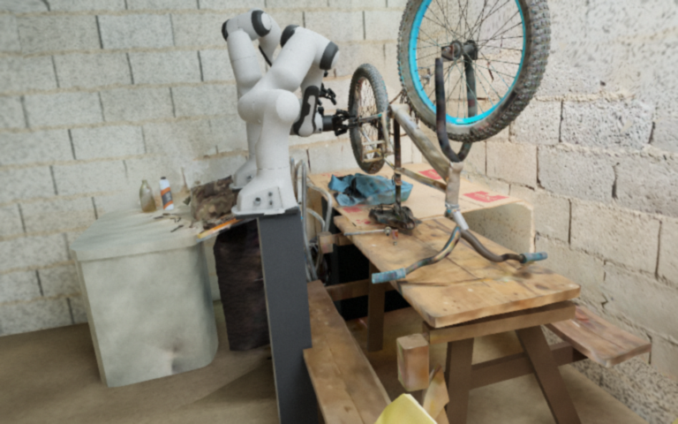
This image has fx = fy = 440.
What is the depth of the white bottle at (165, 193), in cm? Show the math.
Actual span: about 19.5 cm
Edges: (163, 176), (168, 209)
Apparent span = sqrt((168 - 163)^2 + (209 - 176)^2) = 33 px
Depth = focal length * actual span / apparent span = 440 * 19.5 / 33 = 260.0 cm
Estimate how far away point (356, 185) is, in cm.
222.4
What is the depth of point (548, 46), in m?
1.05
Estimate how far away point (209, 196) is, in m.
2.30
